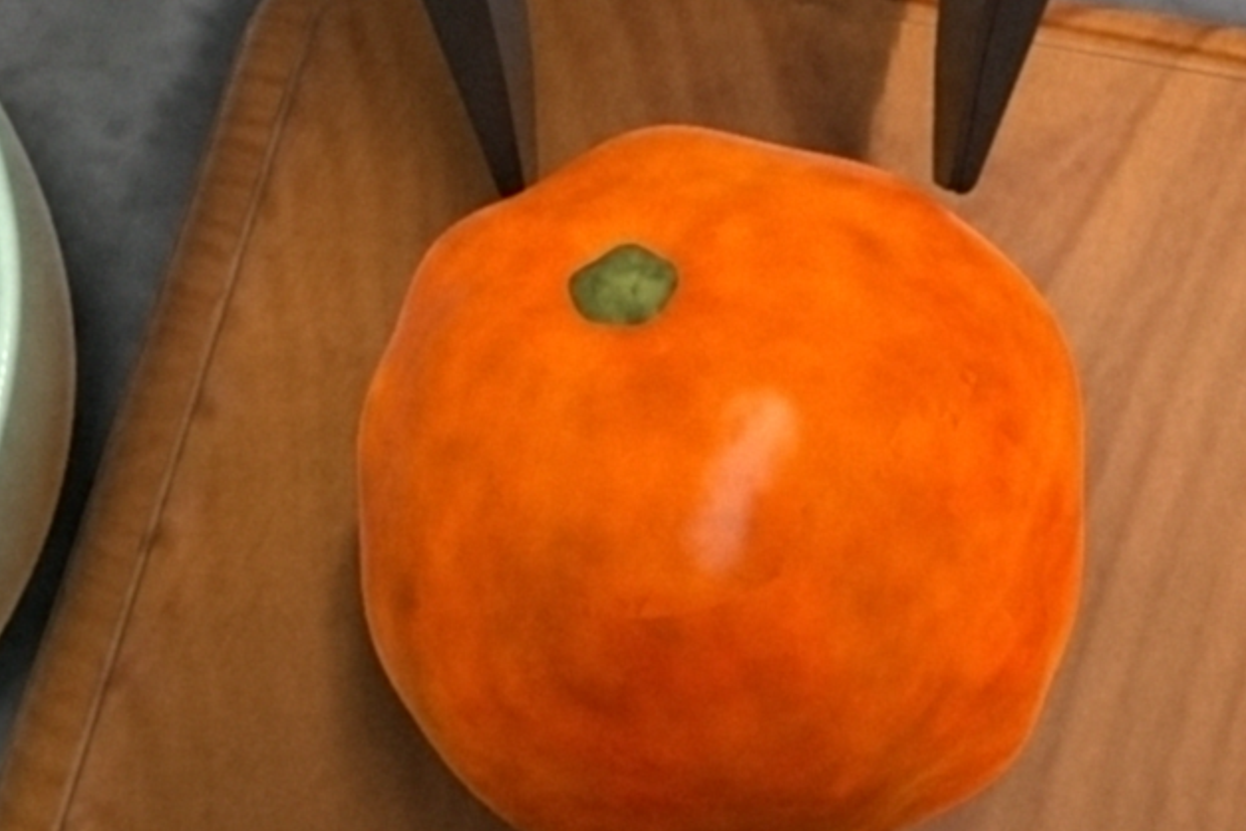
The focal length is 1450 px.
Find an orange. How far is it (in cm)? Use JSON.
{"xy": [825, 402], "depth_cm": 11.6}
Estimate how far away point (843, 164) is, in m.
0.142
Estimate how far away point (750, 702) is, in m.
0.116
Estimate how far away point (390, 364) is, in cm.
13.6
